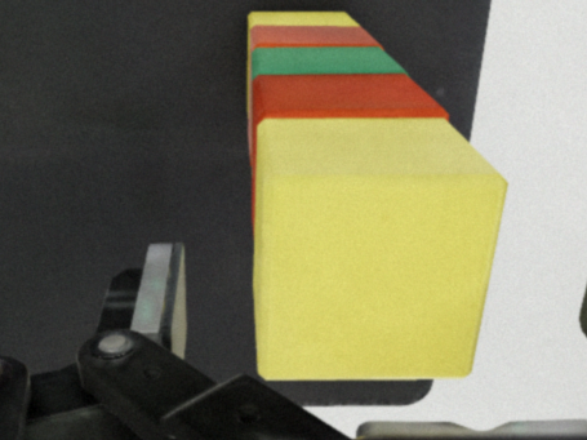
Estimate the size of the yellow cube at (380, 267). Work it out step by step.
Physical span ≈ 6.4 cm
Opposite edges: (380, 118), (380, 379)
Apparent span = 379 − 118 = 261 px
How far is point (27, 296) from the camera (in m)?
0.44
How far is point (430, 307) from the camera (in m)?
0.16
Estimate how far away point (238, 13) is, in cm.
36.7
